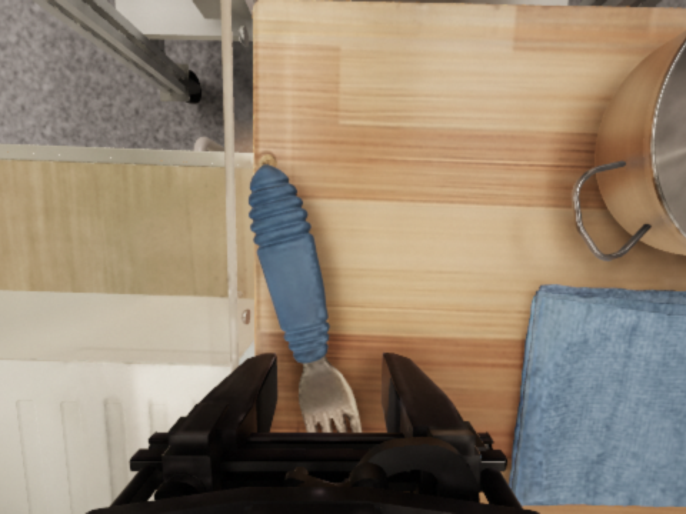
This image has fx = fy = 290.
<question>How far off is the blue cloth at pixel (648, 361) from whoever took this picture?</question>
<answer>about 12.8 cm</answer>
<question>Please estimate how far the spot at pixel (315, 311) lies from the spot at pixel (392, 453).</question>
<answer>about 6.0 cm</answer>
<question>How far back from the lens is the fork at pixel (290, 303)?</question>
<answer>about 11.6 cm</answer>
<question>Would you say the spot at pixel (45, 36) or the spot at pixel (550, 503) is farther from the camera?</question>
<answer>the spot at pixel (45, 36)</answer>
